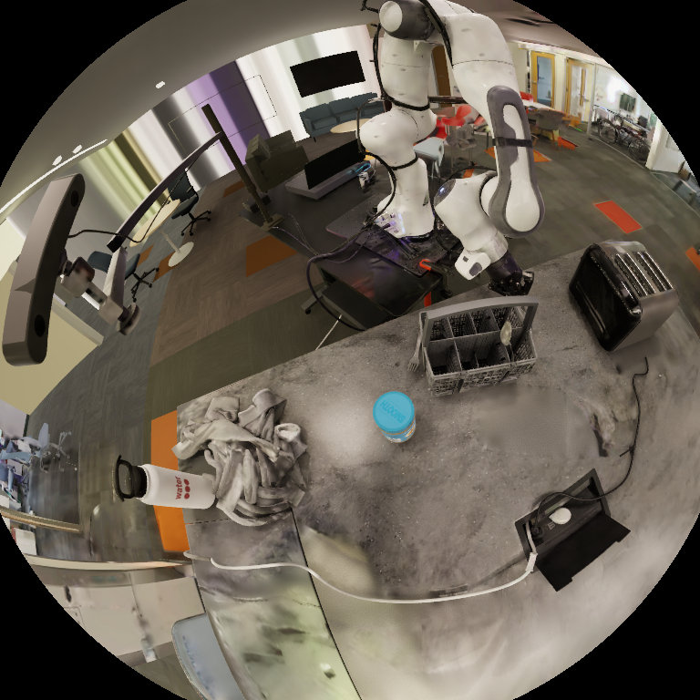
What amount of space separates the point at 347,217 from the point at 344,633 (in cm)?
126.7

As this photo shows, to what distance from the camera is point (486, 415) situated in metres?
0.508

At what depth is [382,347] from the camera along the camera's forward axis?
0.651m

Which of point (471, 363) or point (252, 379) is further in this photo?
point (252, 379)

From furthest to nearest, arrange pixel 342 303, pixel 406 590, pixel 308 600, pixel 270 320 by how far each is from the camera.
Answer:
pixel 270 320 > pixel 342 303 > pixel 308 600 > pixel 406 590

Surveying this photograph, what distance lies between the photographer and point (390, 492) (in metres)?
0.482

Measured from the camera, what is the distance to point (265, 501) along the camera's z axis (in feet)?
1.652

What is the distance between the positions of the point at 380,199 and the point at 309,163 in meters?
0.337

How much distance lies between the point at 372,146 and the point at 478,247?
343mm

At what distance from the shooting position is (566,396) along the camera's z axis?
0.466 m

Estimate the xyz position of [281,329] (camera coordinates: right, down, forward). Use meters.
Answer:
(-0.545, -0.163, 2.058)

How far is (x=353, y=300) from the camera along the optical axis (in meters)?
1.629

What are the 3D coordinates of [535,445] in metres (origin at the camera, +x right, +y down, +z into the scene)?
(0.393, 0.202, 0.443)

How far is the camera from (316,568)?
428 millimetres

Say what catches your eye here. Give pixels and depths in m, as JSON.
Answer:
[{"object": "grey cloth", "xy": [272, 451], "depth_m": 0.491}, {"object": "black outlet lid", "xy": [571, 555], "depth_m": 0.279}, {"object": "grey cutlery basket", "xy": [499, 363], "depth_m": 0.482}, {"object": "white water bottle", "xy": [176, 493], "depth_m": 0.434}, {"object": "white power cable", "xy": [530, 570], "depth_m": 0.296}]

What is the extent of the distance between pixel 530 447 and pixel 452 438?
17.7 centimetres

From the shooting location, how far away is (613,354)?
0.462m

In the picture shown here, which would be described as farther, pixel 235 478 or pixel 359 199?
pixel 359 199
